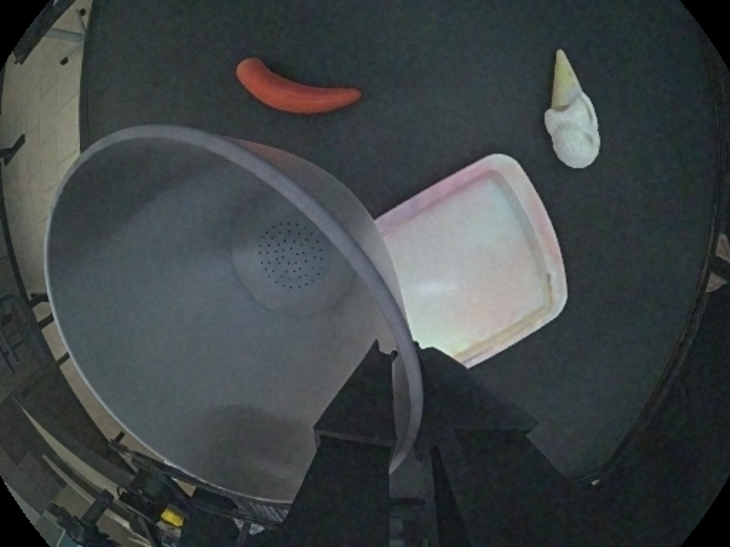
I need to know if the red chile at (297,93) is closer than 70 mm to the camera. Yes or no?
No

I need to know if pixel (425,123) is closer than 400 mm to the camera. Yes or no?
Yes

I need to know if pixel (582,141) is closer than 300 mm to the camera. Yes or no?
Yes

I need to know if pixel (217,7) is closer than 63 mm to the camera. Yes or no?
No

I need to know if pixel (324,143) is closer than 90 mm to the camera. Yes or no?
No

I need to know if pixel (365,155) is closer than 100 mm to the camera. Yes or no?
No

